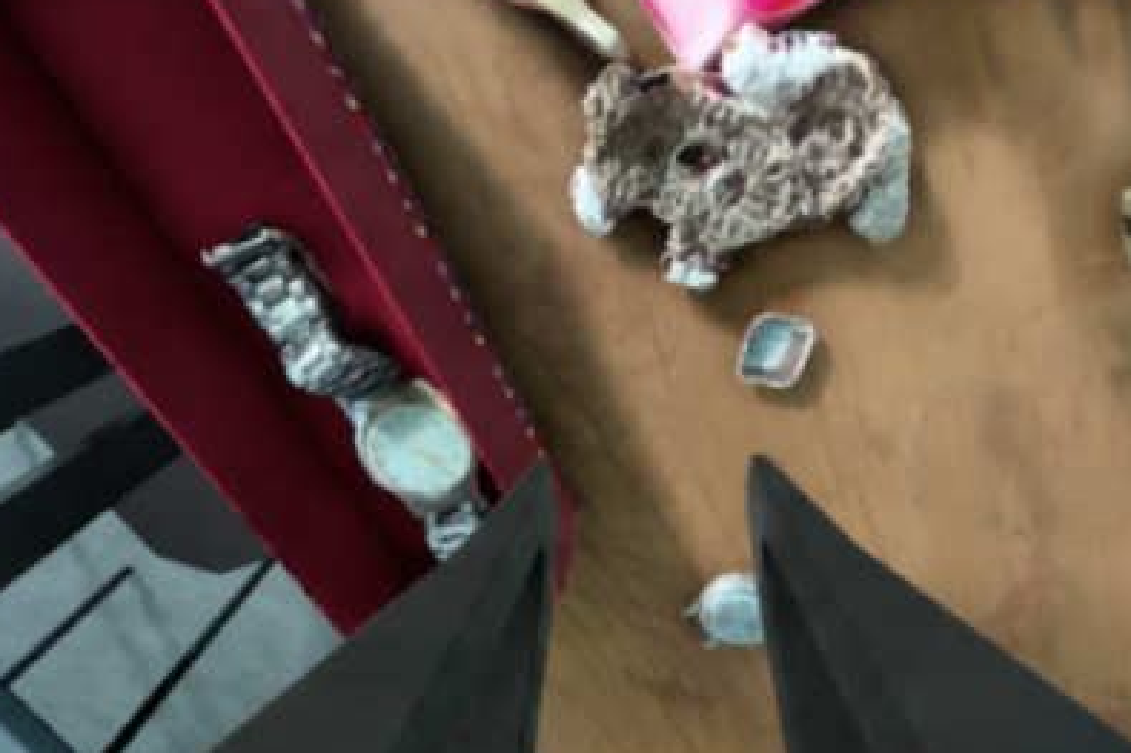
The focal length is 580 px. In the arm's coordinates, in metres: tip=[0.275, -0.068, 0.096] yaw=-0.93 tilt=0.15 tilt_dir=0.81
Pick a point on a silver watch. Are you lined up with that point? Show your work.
Silver watch: pixel (422, 439)
Where the gripper would land: (653, 361)
Gap right in the image ≈ -0.063 m
Gap up in the image ≈ -0.016 m
Image right, in the arm's axes = (cos(yaw), sin(yaw)) = (cos(-0.93), sin(-0.93)) = (0.598, -0.802)
Image up, in the arm's axes = (-sin(yaw), cos(yaw)) = (0.802, 0.598)
Move = gap right * image right + gap up * image up = -0.063 * (0.598, -0.802) + (-0.016) * (0.802, 0.598) = (-0.051, 0.041) m
New position = tip + move = (0.275, -0.068) + (-0.051, 0.041) = (0.224, -0.027) m
Distance to move = sqrt((-0.051)^2 + 0.041^2) = 0.065 m
Lined up (within 0.02 m)? 0.065 >= 0.02, so no
